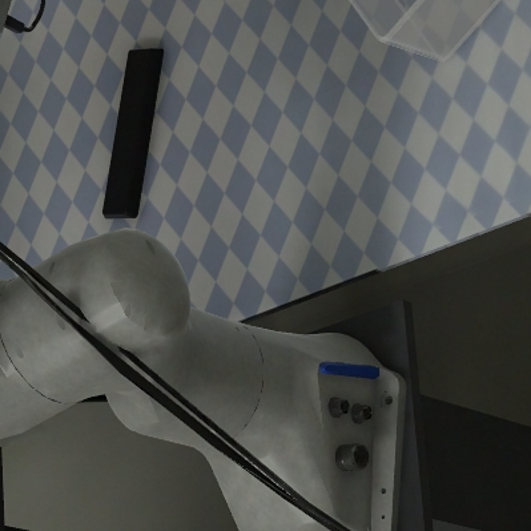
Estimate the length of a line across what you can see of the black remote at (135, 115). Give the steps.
Real span ≈ 16.7 cm
Edge pixels: (119, 218), (146, 48)
Apparent span = √((146 - 119)² + (218 - 48)²) = 172 px
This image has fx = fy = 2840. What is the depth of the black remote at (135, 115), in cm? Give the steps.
Distance from the camera = focal length × real span / apparent span = 2840 × 16.7 / 172 = 275.7 cm
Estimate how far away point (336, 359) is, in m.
2.40
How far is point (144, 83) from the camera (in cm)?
271.4
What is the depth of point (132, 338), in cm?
214.7
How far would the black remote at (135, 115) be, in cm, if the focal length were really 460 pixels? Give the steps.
Distance from the camera = focal length × real span / apparent span = 460 × 16.7 / 172 = 44.7 cm
